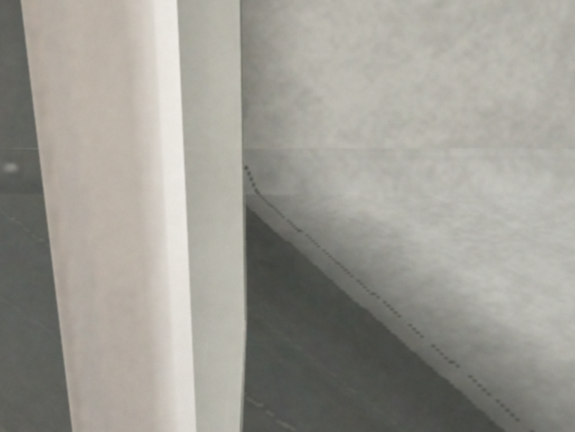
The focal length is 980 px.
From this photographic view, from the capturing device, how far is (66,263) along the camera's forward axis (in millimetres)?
61

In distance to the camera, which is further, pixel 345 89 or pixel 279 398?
pixel 345 89

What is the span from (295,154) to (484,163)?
0.092 metres

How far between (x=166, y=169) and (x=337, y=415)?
27.6 cm

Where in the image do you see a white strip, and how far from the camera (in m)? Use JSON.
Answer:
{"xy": [118, 61], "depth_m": 0.055}

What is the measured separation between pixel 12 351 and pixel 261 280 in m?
0.102

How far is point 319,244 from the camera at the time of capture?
16.82 inches

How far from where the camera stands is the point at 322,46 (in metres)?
0.457

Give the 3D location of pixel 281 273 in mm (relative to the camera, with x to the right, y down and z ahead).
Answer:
(-3, 24, 406)

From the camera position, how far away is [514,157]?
1.573ft

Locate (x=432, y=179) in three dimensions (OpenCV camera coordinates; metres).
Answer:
(0.070, -0.018, 0.474)

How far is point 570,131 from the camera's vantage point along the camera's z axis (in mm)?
478

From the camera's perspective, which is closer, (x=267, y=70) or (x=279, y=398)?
(x=279, y=398)

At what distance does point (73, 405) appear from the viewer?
0.066 meters

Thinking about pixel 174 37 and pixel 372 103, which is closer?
pixel 174 37

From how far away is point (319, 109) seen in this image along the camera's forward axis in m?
0.471

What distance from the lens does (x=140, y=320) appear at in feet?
0.206

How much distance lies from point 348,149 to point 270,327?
5.37 inches
